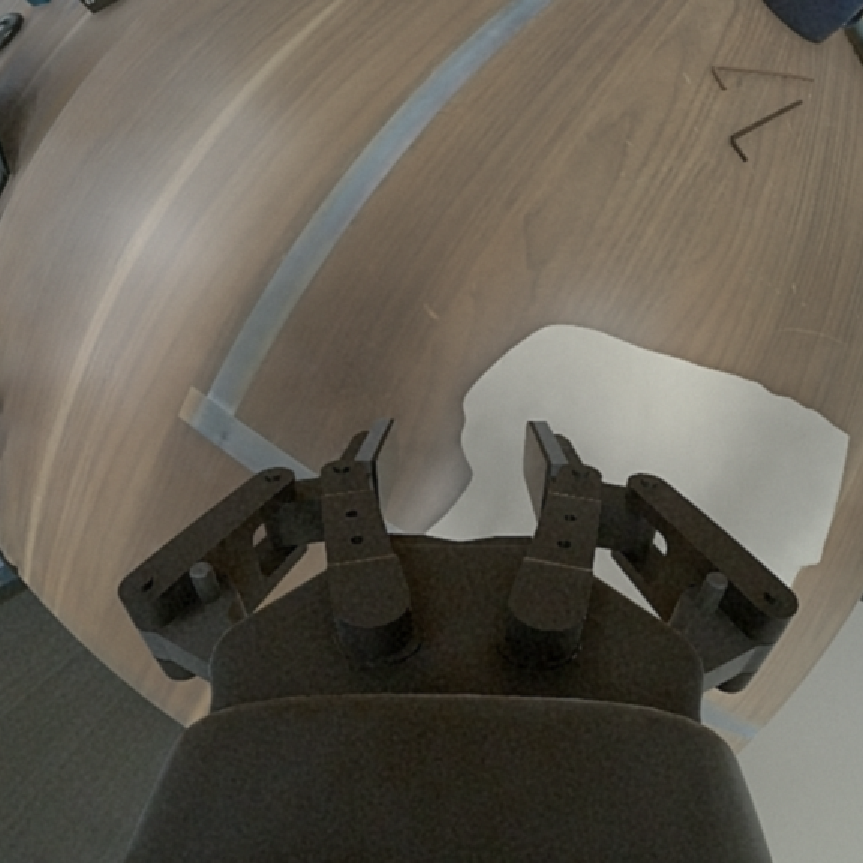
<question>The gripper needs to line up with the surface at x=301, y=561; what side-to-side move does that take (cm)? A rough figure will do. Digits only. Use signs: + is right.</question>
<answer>-8</answer>
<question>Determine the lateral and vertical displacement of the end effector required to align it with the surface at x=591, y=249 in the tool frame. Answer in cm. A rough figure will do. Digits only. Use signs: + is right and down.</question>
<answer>(6, -7)</answer>
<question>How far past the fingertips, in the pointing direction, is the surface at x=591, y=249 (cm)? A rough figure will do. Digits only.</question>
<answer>6</answer>
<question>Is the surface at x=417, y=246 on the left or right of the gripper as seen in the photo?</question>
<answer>left</answer>
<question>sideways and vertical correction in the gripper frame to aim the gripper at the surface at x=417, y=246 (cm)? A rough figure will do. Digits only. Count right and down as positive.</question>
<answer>(-2, -7)</answer>
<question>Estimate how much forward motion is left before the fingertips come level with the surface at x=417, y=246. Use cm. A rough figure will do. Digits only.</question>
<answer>6</answer>
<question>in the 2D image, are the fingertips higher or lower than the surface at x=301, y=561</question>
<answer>higher</answer>
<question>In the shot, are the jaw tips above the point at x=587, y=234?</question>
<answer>no</answer>
